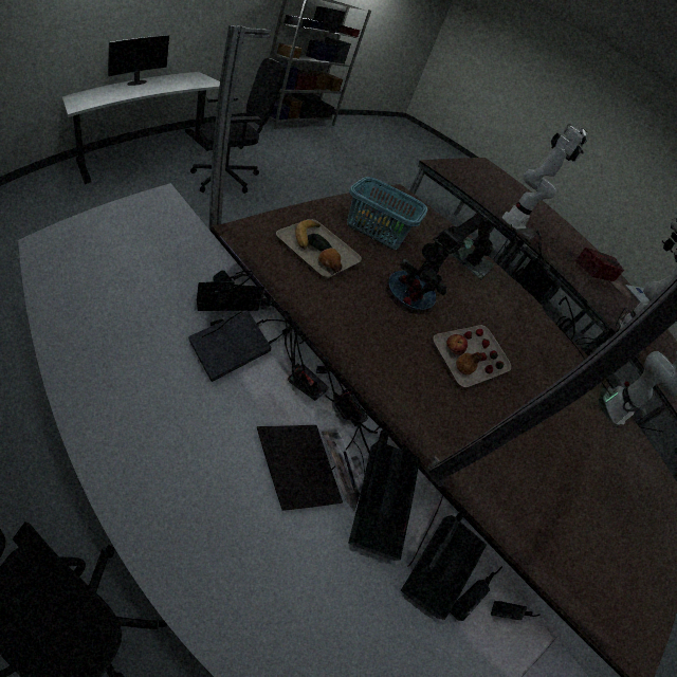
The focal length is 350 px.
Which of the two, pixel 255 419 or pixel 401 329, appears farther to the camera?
pixel 401 329

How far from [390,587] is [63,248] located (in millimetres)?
1525

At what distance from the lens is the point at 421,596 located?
63.7cm

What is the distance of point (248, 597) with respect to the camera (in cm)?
59.0

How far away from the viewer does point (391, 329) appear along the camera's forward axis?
1166mm

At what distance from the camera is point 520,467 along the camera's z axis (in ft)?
3.18

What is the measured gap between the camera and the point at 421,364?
1.11 meters

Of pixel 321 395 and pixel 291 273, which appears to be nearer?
pixel 321 395

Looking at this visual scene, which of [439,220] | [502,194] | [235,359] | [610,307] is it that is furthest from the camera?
[502,194]

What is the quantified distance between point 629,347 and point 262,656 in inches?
35.98

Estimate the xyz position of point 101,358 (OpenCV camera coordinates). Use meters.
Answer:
(-0.667, 0.055, 0.811)

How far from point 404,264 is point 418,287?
165 millimetres

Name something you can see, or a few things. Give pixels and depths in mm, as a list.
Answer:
- light blue basket [381, 185]: 1443 mm
- blue plate [396, 287]: 1293 mm

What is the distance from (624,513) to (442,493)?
942 millimetres

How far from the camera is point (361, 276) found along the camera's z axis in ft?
4.21

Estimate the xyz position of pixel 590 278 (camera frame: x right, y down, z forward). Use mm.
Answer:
(1850, -438, 2037)

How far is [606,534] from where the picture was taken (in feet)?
2.86

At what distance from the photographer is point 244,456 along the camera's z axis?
0.79m
